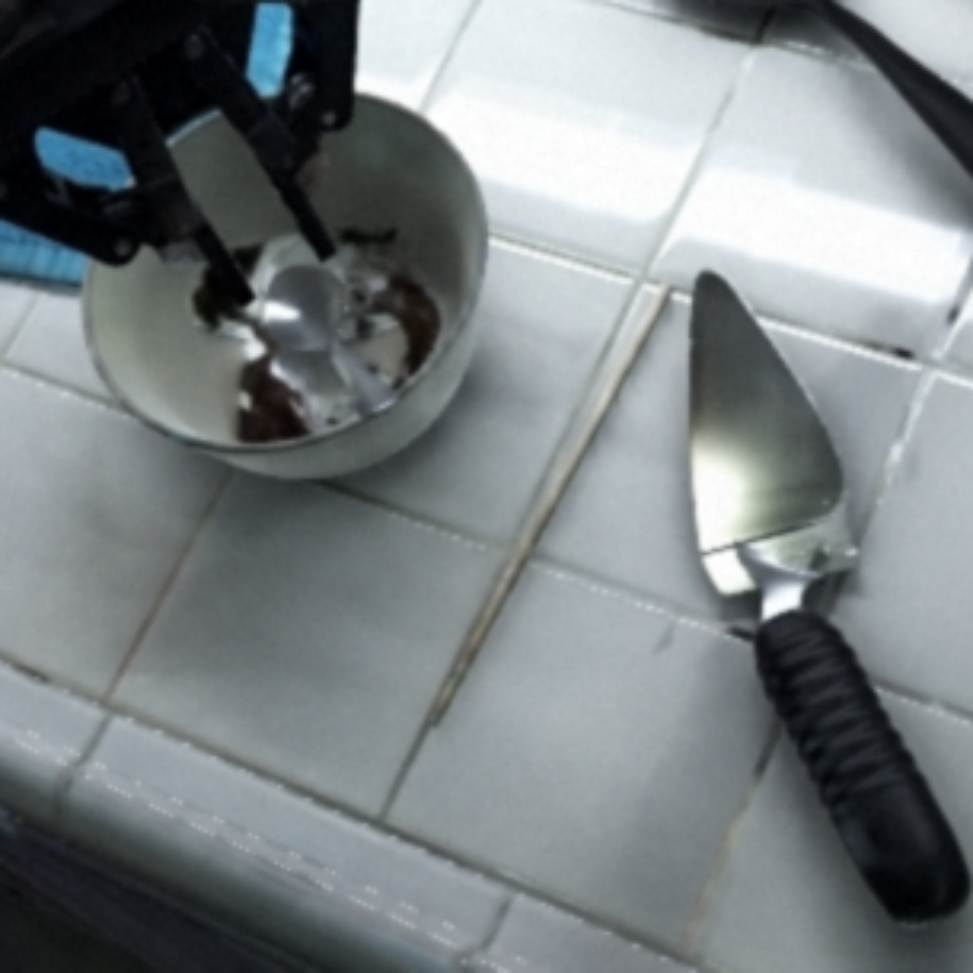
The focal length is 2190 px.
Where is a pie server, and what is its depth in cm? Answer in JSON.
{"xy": [744, 454], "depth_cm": 72.4}
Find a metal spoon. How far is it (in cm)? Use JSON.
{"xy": [314, 291], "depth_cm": 80.9}
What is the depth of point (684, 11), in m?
0.84
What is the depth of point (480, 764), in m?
0.72
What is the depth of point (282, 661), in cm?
75.6
